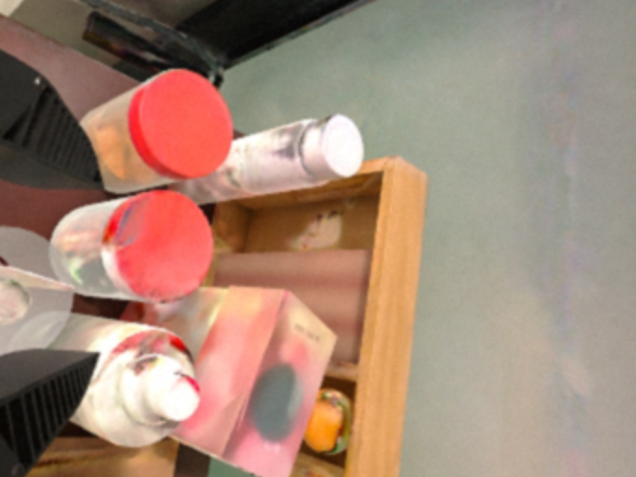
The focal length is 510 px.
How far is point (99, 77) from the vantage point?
1.284ft

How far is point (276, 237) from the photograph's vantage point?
0.458 m

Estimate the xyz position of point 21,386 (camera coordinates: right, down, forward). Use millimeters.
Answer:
(-76, 37, 126)

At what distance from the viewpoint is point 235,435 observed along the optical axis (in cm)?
26.0

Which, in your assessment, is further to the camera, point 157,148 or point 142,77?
point 142,77

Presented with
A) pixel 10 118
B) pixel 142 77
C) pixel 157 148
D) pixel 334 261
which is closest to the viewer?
pixel 10 118

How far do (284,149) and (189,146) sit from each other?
6.2 cm

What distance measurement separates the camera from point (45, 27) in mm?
763

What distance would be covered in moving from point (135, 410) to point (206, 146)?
17.0 cm

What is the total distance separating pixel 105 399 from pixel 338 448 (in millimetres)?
149

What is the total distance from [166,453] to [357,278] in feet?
0.676

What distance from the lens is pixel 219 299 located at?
331mm

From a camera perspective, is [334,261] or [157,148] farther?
[334,261]

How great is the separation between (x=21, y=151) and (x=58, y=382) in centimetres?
6.6

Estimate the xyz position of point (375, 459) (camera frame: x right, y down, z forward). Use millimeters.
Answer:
(32, 129, 309)

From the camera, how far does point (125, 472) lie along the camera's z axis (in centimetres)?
36.9

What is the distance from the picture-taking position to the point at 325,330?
1.027ft

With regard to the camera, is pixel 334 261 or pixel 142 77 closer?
pixel 334 261

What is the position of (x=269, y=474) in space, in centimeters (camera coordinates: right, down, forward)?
(-2.8, 12.4, 27.6)

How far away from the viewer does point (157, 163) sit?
0.310 meters

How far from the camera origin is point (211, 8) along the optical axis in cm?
65.0

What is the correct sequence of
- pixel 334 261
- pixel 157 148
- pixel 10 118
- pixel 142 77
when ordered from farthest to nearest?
pixel 142 77, pixel 334 261, pixel 157 148, pixel 10 118
